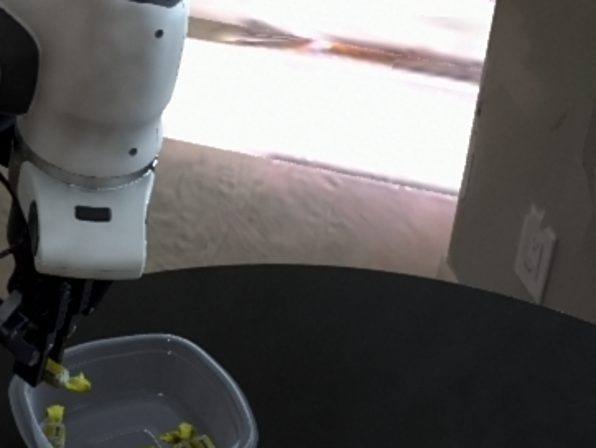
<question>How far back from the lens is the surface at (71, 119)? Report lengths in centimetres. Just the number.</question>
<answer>93</answer>
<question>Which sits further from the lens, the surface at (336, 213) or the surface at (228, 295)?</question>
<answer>surface at (336, 213)</answer>
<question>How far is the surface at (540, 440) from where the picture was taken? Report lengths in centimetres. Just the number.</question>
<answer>134</answer>
